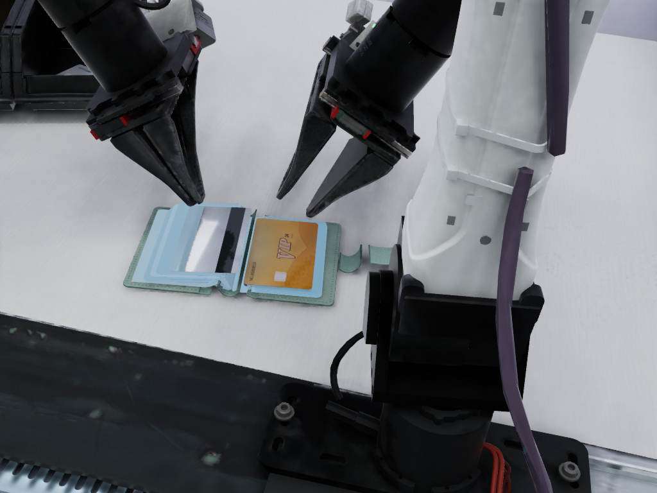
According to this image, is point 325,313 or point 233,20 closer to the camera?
point 325,313

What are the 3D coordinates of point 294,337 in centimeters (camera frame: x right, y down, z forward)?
(-2.5, 6.8, 56.7)

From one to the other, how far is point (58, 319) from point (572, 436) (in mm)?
376

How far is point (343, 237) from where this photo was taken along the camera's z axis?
662mm

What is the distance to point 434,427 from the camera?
1.354 feet

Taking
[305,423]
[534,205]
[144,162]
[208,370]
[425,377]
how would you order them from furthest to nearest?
[144,162] → [208,370] → [305,423] → [425,377] → [534,205]

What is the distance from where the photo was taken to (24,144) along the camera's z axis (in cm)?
74.4

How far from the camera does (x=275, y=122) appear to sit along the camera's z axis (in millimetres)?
805

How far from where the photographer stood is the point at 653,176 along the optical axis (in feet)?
2.525

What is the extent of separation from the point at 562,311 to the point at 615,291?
0.058m

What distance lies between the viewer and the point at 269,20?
1.008m

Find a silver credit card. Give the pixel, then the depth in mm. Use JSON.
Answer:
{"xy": [216, 242], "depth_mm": 619}

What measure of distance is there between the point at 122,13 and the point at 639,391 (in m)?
0.457

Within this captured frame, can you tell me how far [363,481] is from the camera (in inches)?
17.74

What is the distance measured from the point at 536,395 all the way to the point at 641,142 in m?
0.405

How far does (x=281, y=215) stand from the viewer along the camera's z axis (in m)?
0.682

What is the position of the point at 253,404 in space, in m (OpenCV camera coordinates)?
(-0.050, 0.106, 0.513)

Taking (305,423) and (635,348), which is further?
(635,348)

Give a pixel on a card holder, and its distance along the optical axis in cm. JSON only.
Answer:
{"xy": [171, 232], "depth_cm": 62.9}
